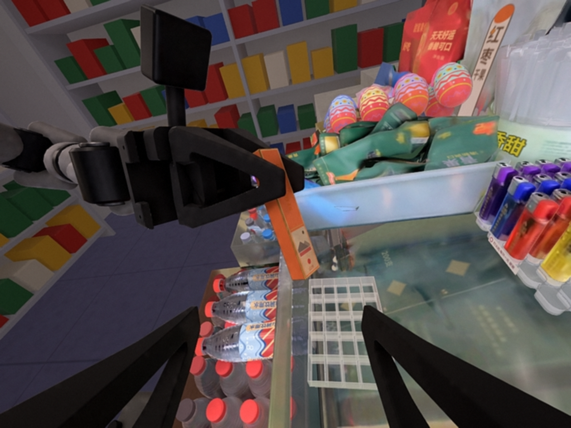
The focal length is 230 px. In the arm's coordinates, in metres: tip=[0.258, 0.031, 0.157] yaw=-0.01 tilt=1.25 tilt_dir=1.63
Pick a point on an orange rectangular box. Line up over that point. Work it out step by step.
Orange rectangular box: at (290, 226)
Where the gripper would land: (315, 394)
Error right in the picture ≈ 0.009 m, after correcting for the viewing angle (in raw pixels, the point is left of the landing spot)
Error up in the picture ≈ 0.046 m
Picture right, in the arm's axes = (cos(yaw), sin(yaw)) = (cos(-0.01), sin(-0.01)) = (1.000, -0.010)
Picture up, in the arm's axes = (-sin(yaw), cos(yaw)) = (0.010, 1.000)
Move = error right × picture right + error up × picture up = 0.009 × (1.000, -0.010) + 0.046 × (0.010, 1.000) = (0.009, 0.046) m
New position = tip + move = (0.258, 0.031) + (0.009, 0.046) = (0.267, 0.077) m
Distance to move = √(0.009² + 0.046²) = 0.047 m
Lined up to begin with (within 0.02 m)? 0.047 ≥ 0.02, so no
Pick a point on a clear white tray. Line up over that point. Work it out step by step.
Clear white tray: at (354, 282)
Where the gripper would land: (315, 394)
Error right in the picture ≈ 0.056 m
Error up in the picture ≈ 0.097 m
Picture right, in the arm's axes = (cos(yaw), sin(yaw)) = (cos(-0.01), sin(-0.01)) = (1.000, -0.010)
Picture up, in the arm's axes = (-sin(yaw), cos(yaw)) = (0.010, 1.000)
Move = error right × picture right + error up × picture up = 0.056 × (1.000, -0.010) + 0.097 × (0.010, 1.000) = (0.057, 0.096) m
New position = tip + move = (0.258, 0.031) + (0.057, 0.096) = (0.315, 0.127) m
Distance to move = √(0.057² + 0.096²) = 0.112 m
Lined up to begin with (within 0.02 m)? 0.112 ≥ 0.02, so no
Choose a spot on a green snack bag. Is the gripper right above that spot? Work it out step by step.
Green snack bag: at (347, 160)
Where the gripper would land: (315, 394)
Error right in the picture ≈ 0.076 m
Error up in the picture ≈ 0.199 m
Picture right, in the arm's axes = (cos(yaw), sin(yaw)) = (cos(-0.01), sin(-0.01)) = (1.000, -0.010)
Picture up, in the arm's axes = (-sin(yaw), cos(yaw)) = (0.010, 1.000)
Move = error right × picture right + error up × picture up = 0.076 × (1.000, -0.010) + 0.199 × (0.010, 1.000) = (0.078, 0.198) m
New position = tip + move = (0.258, 0.031) + (0.078, 0.198) = (0.336, 0.229) m
Distance to move = √(0.078² + 0.198²) = 0.213 m
Lined up (within 0.02 m)? 0.213 ≥ 0.02, so no
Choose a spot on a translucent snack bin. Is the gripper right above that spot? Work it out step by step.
Translucent snack bin: at (447, 184)
Where the gripper would land: (315, 394)
Error right in the picture ≈ 0.188 m
Error up in the picture ≈ 0.179 m
Picture right, in the arm's axes = (cos(yaw), sin(yaw)) = (cos(-0.01), sin(-0.01)) = (1.000, -0.010)
Picture up, in the arm's axes = (-sin(yaw), cos(yaw)) = (0.010, 1.000)
Move = error right × picture right + error up × picture up = 0.188 × (1.000, -0.010) + 0.179 × (0.010, 1.000) = (0.190, 0.177) m
New position = tip + move = (0.258, 0.031) + (0.190, 0.177) = (0.448, 0.208) m
Distance to move = √(0.190² + 0.177²) = 0.260 m
Lined up (within 0.02 m)? 0.260 ≥ 0.02, so no
